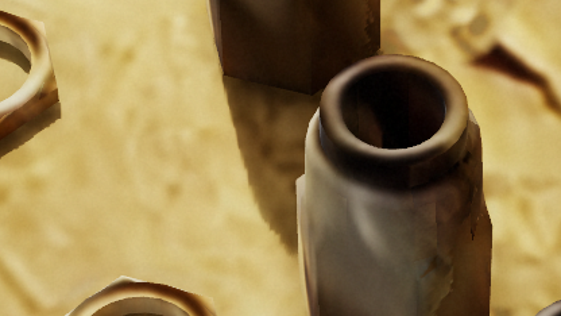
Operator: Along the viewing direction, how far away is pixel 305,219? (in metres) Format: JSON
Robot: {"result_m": 0.48}
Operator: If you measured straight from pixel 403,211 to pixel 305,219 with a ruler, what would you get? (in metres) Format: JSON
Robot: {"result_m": 0.02}
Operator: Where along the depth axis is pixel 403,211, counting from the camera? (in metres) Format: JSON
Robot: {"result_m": 0.46}
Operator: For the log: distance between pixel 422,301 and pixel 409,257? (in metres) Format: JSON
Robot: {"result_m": 0.01}
